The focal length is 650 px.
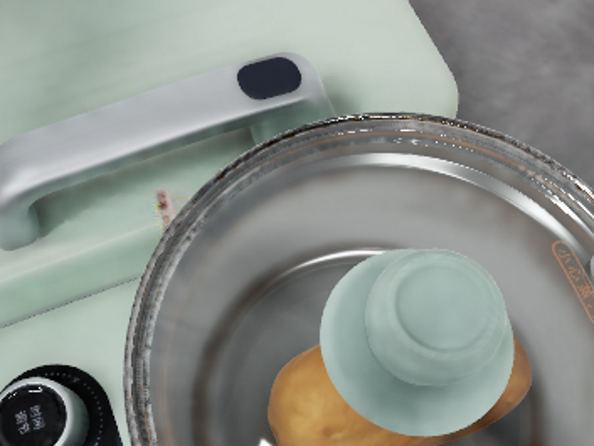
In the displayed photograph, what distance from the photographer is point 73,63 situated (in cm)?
28.8

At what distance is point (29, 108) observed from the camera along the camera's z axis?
27.7 centimetres

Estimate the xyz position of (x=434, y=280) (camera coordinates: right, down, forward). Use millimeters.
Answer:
(30, 13, 143)

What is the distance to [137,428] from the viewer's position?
16.7cm

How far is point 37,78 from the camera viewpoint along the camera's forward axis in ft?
0.932

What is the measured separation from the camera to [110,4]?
0.302 metres

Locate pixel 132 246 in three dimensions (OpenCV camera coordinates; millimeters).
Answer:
(-66, 10, 258)

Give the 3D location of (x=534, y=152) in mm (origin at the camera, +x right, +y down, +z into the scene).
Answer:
(73, -21, 204)

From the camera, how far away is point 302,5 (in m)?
0.304

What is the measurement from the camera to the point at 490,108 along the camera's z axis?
0.390 metres

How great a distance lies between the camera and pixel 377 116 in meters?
0.209

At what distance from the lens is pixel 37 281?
0.826 ft
